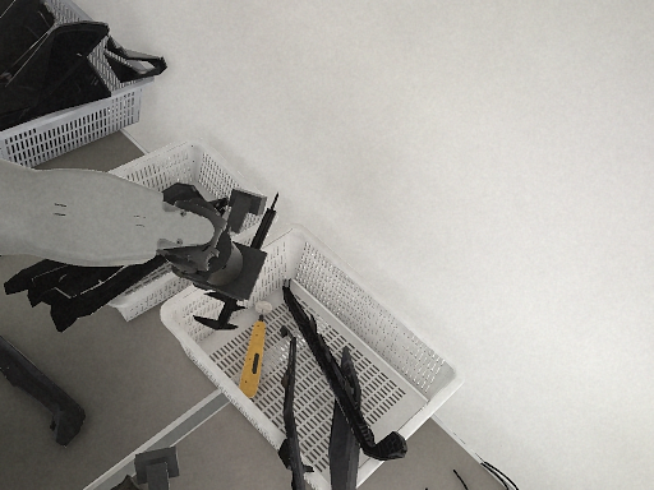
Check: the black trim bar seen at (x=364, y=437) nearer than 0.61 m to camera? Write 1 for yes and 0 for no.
0
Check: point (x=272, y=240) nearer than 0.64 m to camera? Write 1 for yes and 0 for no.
0
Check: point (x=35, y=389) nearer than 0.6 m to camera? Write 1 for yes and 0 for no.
0
